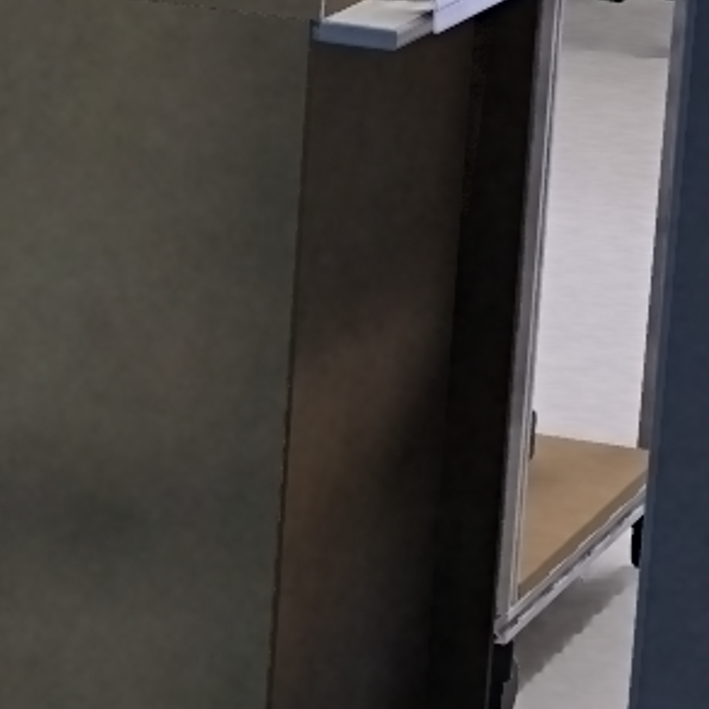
Estimate the true distance between the surface at 223,623 and the surface at 494,248.

Approximately 0.31 m.

The surface at 223,623 — depth?

Estimated at 2.36 m.

What distance is there between the surface at 3,54 and the surface at 630,523?

Looks like 1.00 m.

Measure how much further back the surface at 613,664 is relative to the surface at 3,54.

0.80 m, approximately.

For this image, determine the depth of the surface at 349,262.

Estimated at 2.39 m.

For this image, is the surface at 482,434 less than 1.6 m away from the camera?

Nope.

Give the depth of the surface at 630,523 relative to the camera.

Around 3.23 m.

For this image, determine the depth of the surface at 494,248.

Roughly 2.56 m from the viewpoint.

